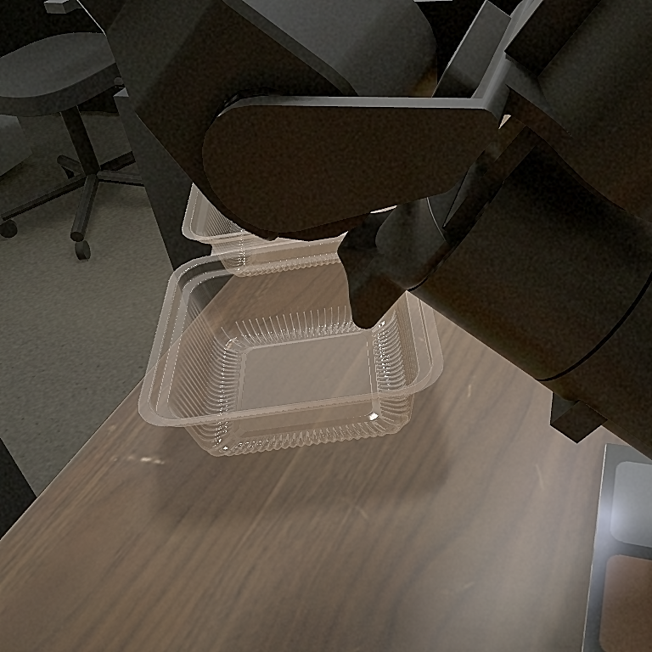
> Report the depth value at pixel (422,471).
(1) 0.338 m
(2) 0.156 m
(3) 0.230 m
(1) 0.338 m
> Report the depth value at pixel (650,480).
(1) 0.051 m
(2) 0.166 m
(3) 0.298 m
(4) 0.092 m
(3) 0.298 m
> Report the depth value at pixel (559,152).
(1) 0.801 m
(2) 0.376 m
(3) 0.083 m
(4) 0.176 m
(4) 0.176 m
> Report the depth value at pixel (619,589).
(1) 0.060 m
(2) 0.266 m
(3) 0.029 m
(4) 0.127 m
(2) 0.266 m
> Report the depth value at pixel (186,506).
(1) 0.533 m
(2) 0.345 m
(2) 0.345 m
> Report the depth value at pixel (333,234).
(1) 0.137 m
(2) 0.212 m
(3) 0.088 m
(2) 0.212 m
> How far back from the lens is pixel (514,385)?
(1) 0.120 m
(2) 0.174 m
(3) 0.254 m
(4) 0.370 m
(4) 0.370 m
